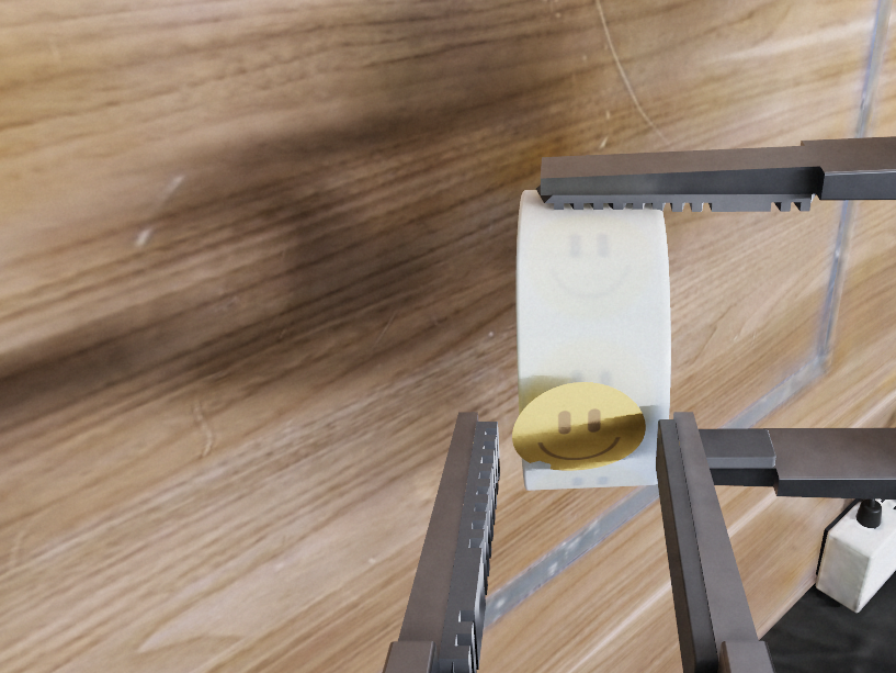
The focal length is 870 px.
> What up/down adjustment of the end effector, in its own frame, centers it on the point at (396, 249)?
The gripper's vertical error to the point at (396, 249), expressed in its own frame, is 32 mm down.
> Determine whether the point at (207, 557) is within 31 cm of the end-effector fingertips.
Yes.
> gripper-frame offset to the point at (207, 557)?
It's 127 mm to the left, 121 mm down and 94 mm forward.
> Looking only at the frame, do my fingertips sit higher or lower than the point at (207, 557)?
In the frame, the fingertips appear higher than the point at (207, 557).
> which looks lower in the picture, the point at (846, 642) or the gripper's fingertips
The point at (846, 642) is lower in the picture.
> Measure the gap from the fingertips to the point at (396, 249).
My estimate: 173 mm.
